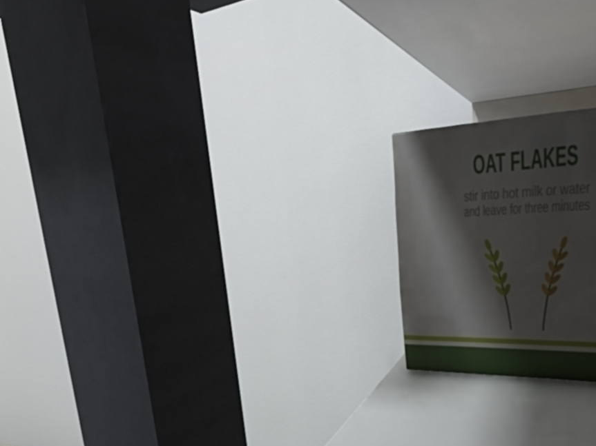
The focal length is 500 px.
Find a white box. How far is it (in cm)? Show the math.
Location: (572, 274)
Edges: (529, 377), (538, 113)
Size in pixels = √((538 - 529)² + (377 - 113)²) = 264 px
Real size ≈ 13.4 cm
Depth = focal length · real size / size in pixels = 500 · 13.4 / 264 = 25.4 cm
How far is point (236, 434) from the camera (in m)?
0.243
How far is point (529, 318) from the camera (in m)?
0.259
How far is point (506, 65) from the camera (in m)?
0.400
